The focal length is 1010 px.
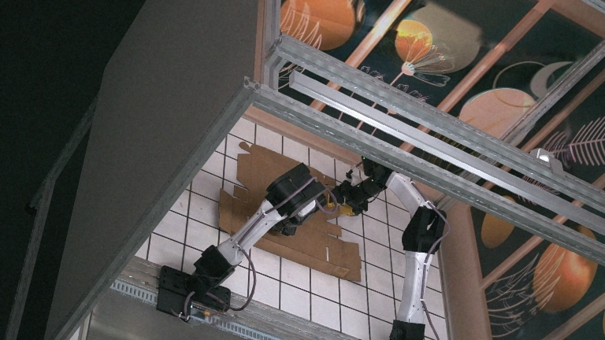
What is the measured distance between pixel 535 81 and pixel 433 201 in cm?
60.8

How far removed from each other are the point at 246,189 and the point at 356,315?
0.493 metres

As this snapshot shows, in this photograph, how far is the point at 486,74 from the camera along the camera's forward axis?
312.5 cm

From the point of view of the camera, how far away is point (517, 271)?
9.890 feet

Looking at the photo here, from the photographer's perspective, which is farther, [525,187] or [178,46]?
[178,46]

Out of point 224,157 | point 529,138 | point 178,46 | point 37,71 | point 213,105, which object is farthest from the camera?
point 37,71

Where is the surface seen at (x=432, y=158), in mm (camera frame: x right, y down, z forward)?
(436, -38, 3383)

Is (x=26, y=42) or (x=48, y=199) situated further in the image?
(x=26, y=42)

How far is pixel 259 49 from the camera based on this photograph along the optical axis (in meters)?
1.806

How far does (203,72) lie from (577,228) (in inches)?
51.92

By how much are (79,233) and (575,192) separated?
1209 mm

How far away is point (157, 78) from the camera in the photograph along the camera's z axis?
2.391 m

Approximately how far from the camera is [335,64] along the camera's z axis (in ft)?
5.843

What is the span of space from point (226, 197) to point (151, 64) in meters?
0.536

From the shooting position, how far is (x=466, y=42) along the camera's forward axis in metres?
3.039

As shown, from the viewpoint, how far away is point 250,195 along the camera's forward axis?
9.767 ft

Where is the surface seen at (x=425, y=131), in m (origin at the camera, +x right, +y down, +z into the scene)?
(0.404, -0.125, 3.297)

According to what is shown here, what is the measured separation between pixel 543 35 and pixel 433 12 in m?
0.348

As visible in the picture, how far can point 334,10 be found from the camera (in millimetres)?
2956

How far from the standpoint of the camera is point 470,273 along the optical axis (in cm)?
322.9

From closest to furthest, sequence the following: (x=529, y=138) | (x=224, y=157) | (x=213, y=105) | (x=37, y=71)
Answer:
(x=213, y=105), (x=224, y=157), (x=529, y=138), (x=37, y=71)

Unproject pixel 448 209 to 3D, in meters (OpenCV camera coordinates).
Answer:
(0.508, 0.138, 3.493)

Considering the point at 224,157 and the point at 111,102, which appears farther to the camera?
the point at 224,157
